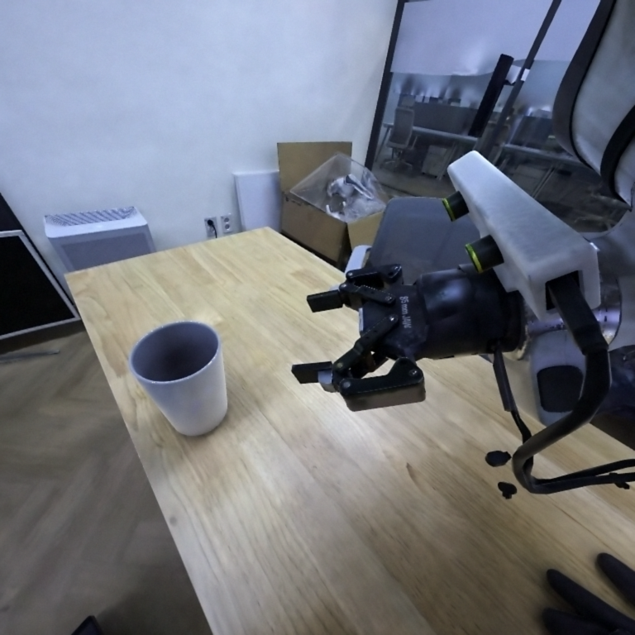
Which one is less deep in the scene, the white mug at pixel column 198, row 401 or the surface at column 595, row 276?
the surface at column 595, row 276
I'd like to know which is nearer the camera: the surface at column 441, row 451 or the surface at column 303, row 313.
the surface at column 441, row 451
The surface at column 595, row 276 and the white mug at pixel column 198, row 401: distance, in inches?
about 12.0 in
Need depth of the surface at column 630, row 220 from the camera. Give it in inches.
about 5.8 in
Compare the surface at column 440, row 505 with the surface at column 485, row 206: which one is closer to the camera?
the surface at column 485, row 206
